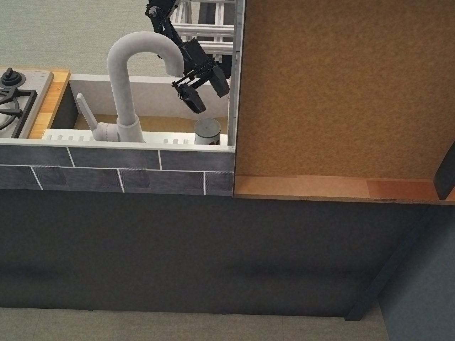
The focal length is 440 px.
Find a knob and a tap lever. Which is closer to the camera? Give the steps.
Knob: at (14, 78), depth ≈ 81.8 cm
Tap lever: at (101, 136), depth ≈ 69.8 cm
Depths: 69.8 < 81.8
Closer: tap lever
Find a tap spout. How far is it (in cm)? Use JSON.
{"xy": [128, 41], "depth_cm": 57.6}
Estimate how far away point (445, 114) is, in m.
0.615
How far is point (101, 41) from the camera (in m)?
1.835
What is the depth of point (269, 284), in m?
0.970
